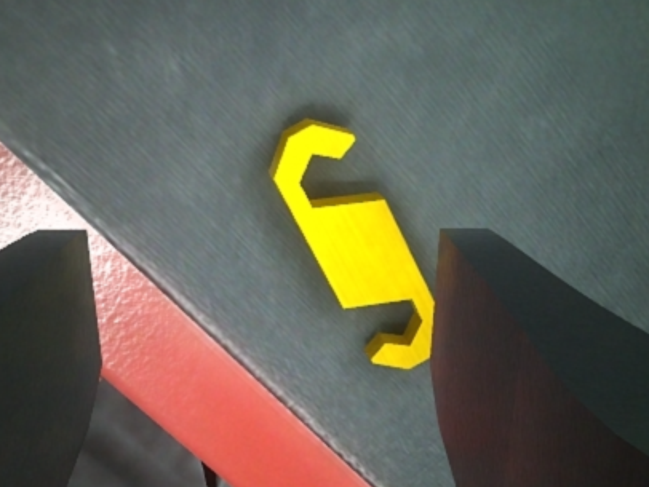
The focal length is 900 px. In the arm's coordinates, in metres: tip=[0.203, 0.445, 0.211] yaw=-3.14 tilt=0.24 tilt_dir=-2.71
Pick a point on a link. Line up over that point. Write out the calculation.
Link: at (370, 262)
Going straight down, the gripper lands at: (175, 103)
Error right in the picture ≈ 0.051 m
Error up in the picture ≈ -0.044 m
Picture right, in the arm's axes = (cos(yaw), sin(yaw)) = (cos(-3.14), sin(-3.14)) = (-1.000, -0.002)
Picture up, in the arm's axes = (-sin(yaw), cos(yaw)) = (0.002, -1.000)
Move = error right × picture right + error up × picture up = 0.051 × (-1.000, -0.002) + (-0.044) × (0.002, -1.000) = (-0.051, 0.044) m
New position = tip + move = (0.203, 0.445) + (-0.051, 0.044) = (0.152, 0.489) m
Length of the move = √((-0.051)² + 0.044²) = 0.067 m
Already lined up (within 0.02 m)? 0.067 ≥ 0.02, so no
